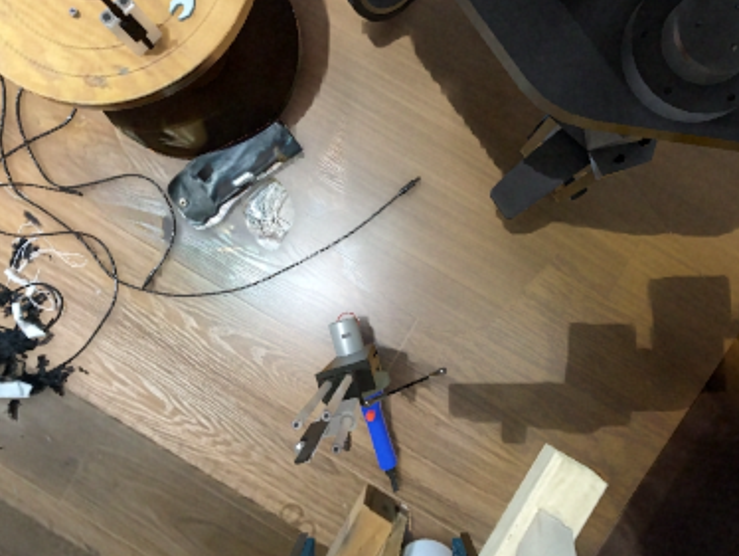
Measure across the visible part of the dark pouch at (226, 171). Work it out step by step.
Actual size ≈ 21.1 cm
Edge pixels: (179, 212), (284, 123)
Apparent size = √((284 − 179)² + (212 − 123)²) = 138 px
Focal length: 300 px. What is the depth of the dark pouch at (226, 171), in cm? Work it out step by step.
Depth = focal length × actual size ÷ apparent size = 300 × 21.1 ÷ 138 = 45.9 cm
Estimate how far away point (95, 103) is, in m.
0.328
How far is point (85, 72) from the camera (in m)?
0.327
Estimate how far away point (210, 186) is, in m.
0.456
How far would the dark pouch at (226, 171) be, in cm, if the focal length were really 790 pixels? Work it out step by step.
Depth = focal length × actual size ÷ apparent size = 790 × 21.1 ÷ 138 = 120.8 cm
